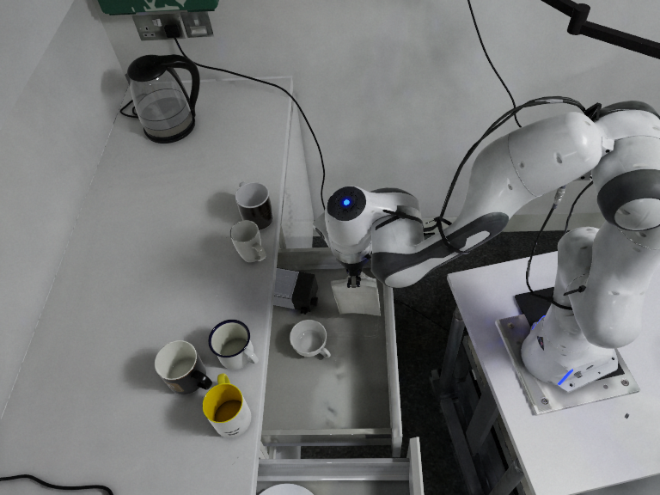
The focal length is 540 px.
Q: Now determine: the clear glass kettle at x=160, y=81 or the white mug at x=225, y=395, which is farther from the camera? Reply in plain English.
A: Looks like the clear glass kettle.
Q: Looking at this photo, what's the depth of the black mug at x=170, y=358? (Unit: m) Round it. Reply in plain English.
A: Estimated at 1.2 metres.
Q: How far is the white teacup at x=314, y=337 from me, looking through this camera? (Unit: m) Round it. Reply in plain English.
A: Roughly 1.5 metres from the viewpoint.
